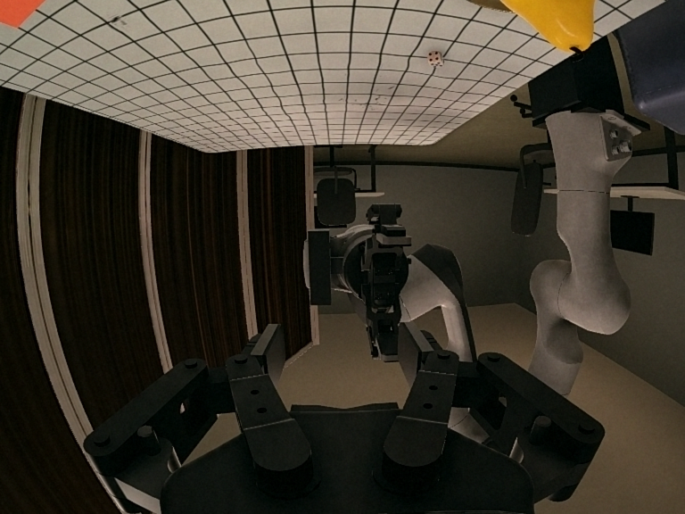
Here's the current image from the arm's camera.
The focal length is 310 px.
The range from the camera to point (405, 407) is 7 cm.
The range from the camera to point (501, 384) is 8 cm.
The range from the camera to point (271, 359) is 12 cm.
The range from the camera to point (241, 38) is 25 cm.
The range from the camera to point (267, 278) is 132 cm.
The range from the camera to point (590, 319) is 38 cm.
